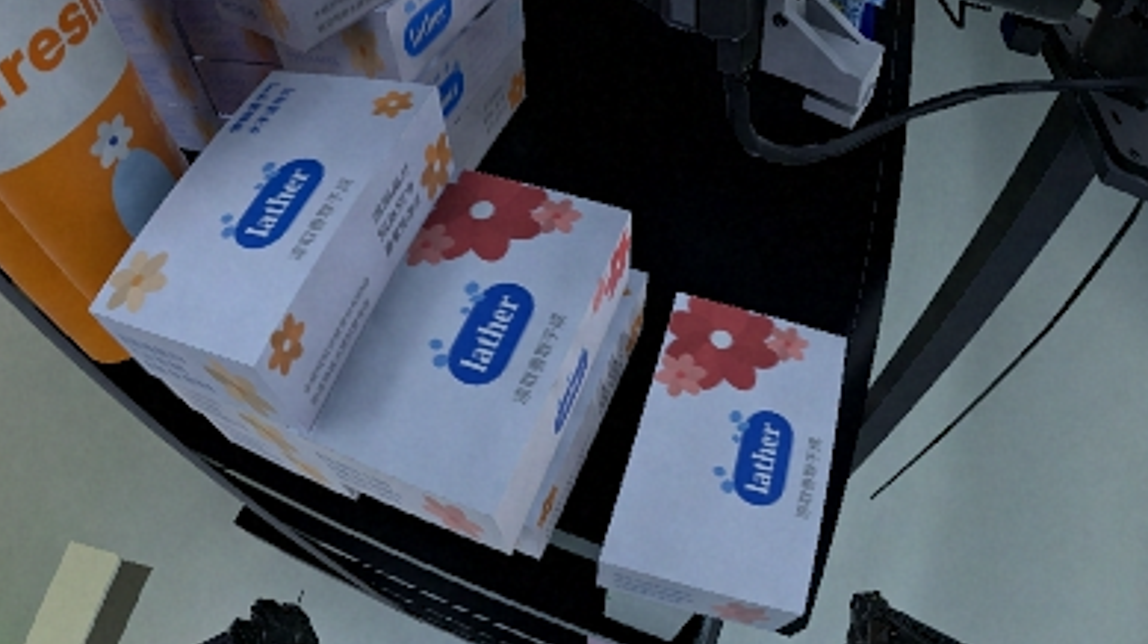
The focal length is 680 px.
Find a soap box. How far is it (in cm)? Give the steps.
Position in the image: (441, 350)
Opposite edges: (377, 301), (581, 389)
Span in pixels = √((581 − 377)² + (389 − 301)²) = 222 px
True span ≈ 6.2 cm
Distance = focal length × true span / span in pixels = 680 × 6.2 / 222 = 19.0 cm
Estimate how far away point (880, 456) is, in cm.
142.6
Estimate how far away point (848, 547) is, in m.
1.334
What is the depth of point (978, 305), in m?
0.560
